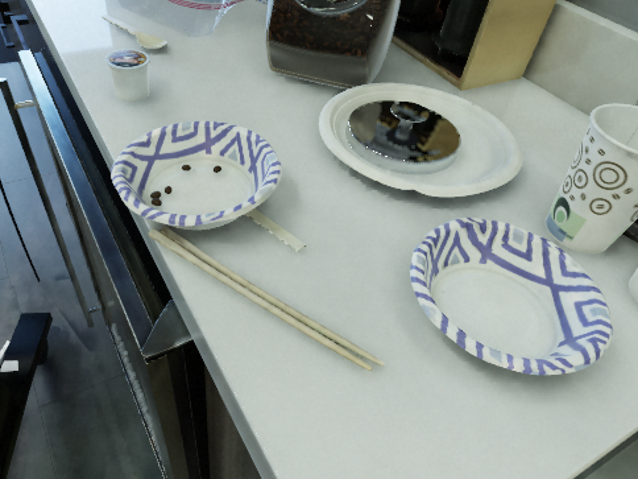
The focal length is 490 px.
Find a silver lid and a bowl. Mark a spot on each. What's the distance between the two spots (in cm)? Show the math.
Silver lid: at (409, 135), depth ~ 54.5 cm
Bowl: at (175, 144), depth ~ 49.2 cm
Offset across the image ~ 24.7 cm
Depth offset = 54.5 - 49.2 = 5.3 cm
Distance = sqrt(offset across the image**2 + depth offset**2) = sqrt(24.7**2 + 5.3**2) = 25.3 cm
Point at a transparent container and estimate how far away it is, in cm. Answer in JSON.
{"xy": [307, 44], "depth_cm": 58.2}
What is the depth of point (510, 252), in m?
0.43
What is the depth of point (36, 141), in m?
1.93
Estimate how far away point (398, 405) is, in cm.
34.0
